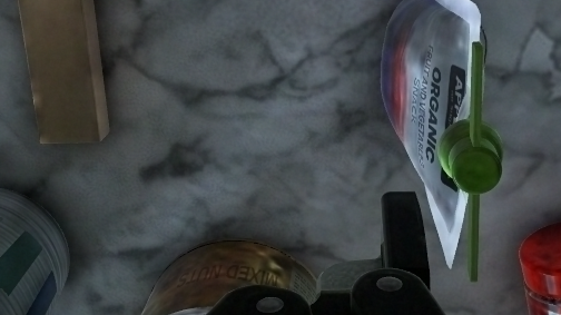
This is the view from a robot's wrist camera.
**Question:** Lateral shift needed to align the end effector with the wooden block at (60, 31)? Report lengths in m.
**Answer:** 0.142 meters to the left.

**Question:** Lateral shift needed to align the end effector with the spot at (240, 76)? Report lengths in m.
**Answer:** 0.076 meters to the left.

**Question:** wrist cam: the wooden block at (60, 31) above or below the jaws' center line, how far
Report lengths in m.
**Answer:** 0.013 meters up.

